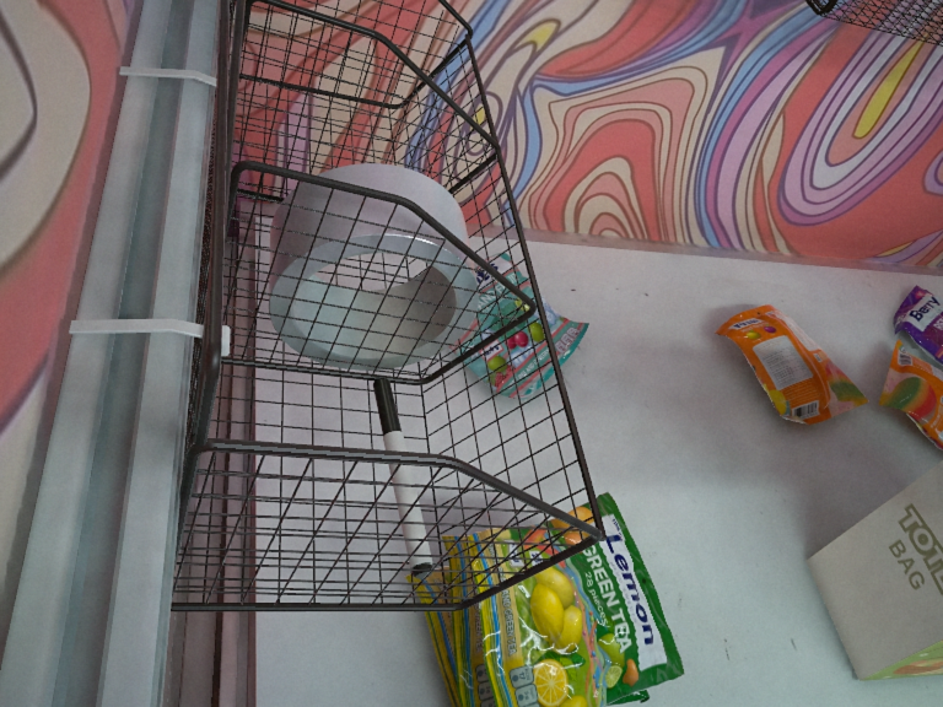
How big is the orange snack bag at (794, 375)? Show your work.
Actual size ~ 15.1 cm
Opposite edges: (736, 314), (833, 416)
Size in the image = sqrt((833 - 736)**2 + (416 - 314)**2) = 141 px
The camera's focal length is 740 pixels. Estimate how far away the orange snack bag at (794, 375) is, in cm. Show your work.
Depth = focal length * actual size / size in the image = 740 * 15.1 / 141 = 79.2 cm
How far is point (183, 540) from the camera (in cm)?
60.9
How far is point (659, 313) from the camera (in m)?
0.862
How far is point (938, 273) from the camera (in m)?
1.114
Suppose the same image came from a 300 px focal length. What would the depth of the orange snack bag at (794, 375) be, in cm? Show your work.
Depth = focal length * actual size / size in the image = 300 * 15.1 / 141 = 32.1 cm
